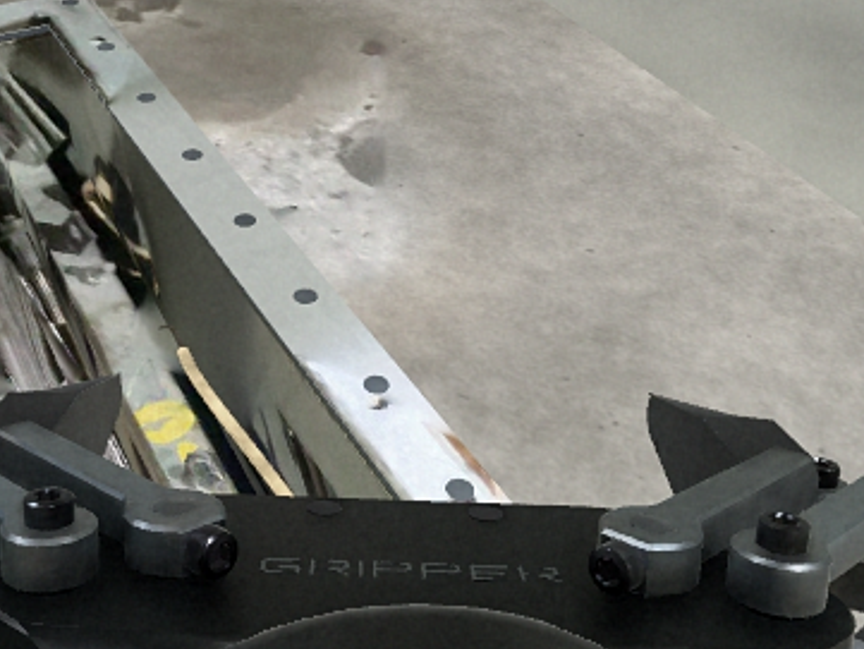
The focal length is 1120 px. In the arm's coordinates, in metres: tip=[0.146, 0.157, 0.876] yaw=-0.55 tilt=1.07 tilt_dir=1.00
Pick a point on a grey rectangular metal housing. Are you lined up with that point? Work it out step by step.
Grey rectangular metal housing: at (326, 331)
Where the gripper would land if lowered straight down: below the image
Gap right in the image ≈ -0.009 m
Gap up in the image ≈ 0.306 m
Image right, in the arm's axes = (cos(yaw), sin(yaw)) = (cos(-0.55), sin(-0.55)) = (0.853, -0.523)
Image up, in the arm's axes = (-sin(yaw), cos(yaw)) = (0.523, 0.853)
Move = gap right * image right + gap up * image up = -0.009 * (0.853, -0.523) + 0.306 * (0.523, 0.853) = (0.152, 0.266) m
Goal = tip + move = (0.146, 0.157) + (0.152, 0.266) = (0.298, 0.423) m
Distance to move = sqrt(0.152^2 + 0.266^2) = 0.306 m
Lined up (within 0.02 m)? 0.306 >= 0.02, so no
